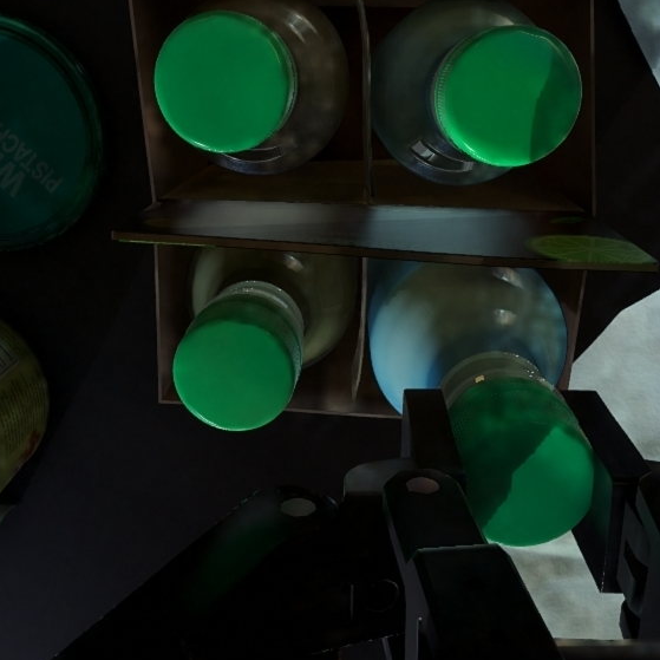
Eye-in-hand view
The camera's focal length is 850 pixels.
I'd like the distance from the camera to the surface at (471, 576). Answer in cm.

That's 9.7 centimetres.

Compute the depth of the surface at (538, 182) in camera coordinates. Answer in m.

0.264 metres.

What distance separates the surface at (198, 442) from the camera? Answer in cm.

35.8 centimetres from the camera.

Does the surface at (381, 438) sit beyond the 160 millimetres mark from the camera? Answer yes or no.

yes

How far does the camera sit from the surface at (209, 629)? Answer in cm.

Approximately 9.7 centimetres.

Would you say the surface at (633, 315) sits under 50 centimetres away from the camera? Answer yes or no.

yes

